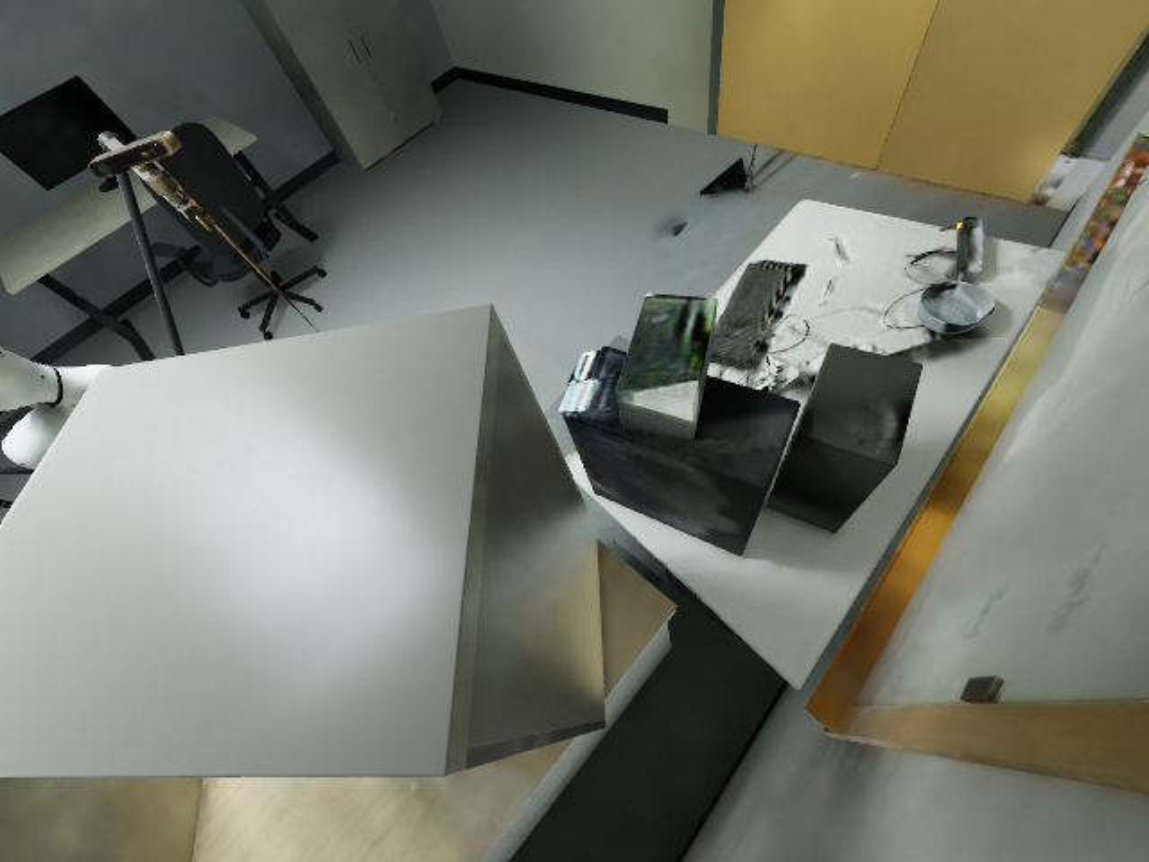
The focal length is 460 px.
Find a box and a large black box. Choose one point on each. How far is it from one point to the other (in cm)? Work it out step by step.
Box: at (649, 387), depth: about 74.9 cm
Large black box: at (727, 478), depth: about 78.0 cm
Offset in the image plane: about 20.6 cm
Depth offset = 78.0 - 74.9 = 3.1 cm
Distance = sqrt(offset in the image plane^2 + depth offset^2) = sqrt(20.6^2 + 3.1^2) = 20.8 cm
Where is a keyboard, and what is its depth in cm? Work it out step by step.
Location: (747, 302)
Edge pixels: (729, 303), (769, 323)
Span in pixels = sqrt((769 - 729)^2 + (323 - 303)^2) = 45 px
Physical span: about 14.4 cm
Depth = focal length * physical span / span in pixels = 460 * 14.4 / 45 = 147.2 cm
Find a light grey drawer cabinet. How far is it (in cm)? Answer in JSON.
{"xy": [429, 627], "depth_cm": 30.7}
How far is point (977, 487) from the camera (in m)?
0.85
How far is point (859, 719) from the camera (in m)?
0.68
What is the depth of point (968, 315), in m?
1.28
